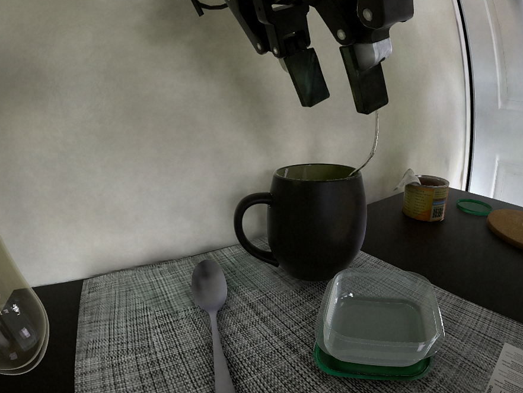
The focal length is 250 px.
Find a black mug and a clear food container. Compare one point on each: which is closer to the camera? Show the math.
Black mug: pixel (309, 245), depth: about 21.2 cm
Clear food container: pixel (385, 327), depth: about 16.1 cm
Comparison: 16.1 < 21.2
Answer: clear food container
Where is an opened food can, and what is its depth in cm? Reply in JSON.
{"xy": [430, 203], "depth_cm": 33.8}
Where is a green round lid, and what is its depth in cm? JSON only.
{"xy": [461, 205], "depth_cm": 38.9}
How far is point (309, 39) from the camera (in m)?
0.144
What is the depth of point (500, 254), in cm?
21.7
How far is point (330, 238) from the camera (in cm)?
20.7
